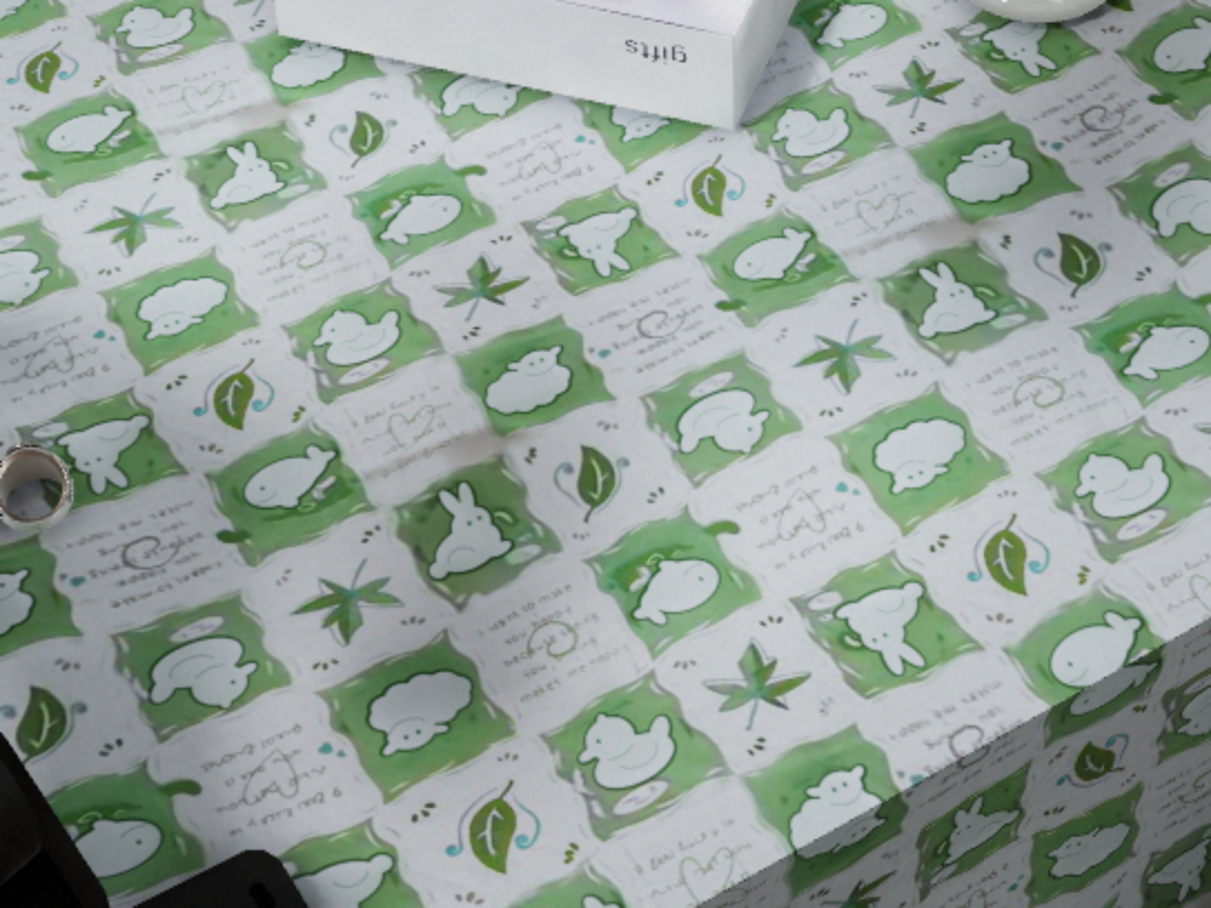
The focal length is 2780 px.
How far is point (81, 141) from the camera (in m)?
1.055
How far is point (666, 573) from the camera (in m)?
0.900
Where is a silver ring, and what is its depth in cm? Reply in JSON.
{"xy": [41, 466], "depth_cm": 92.4}
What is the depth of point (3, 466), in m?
0.916
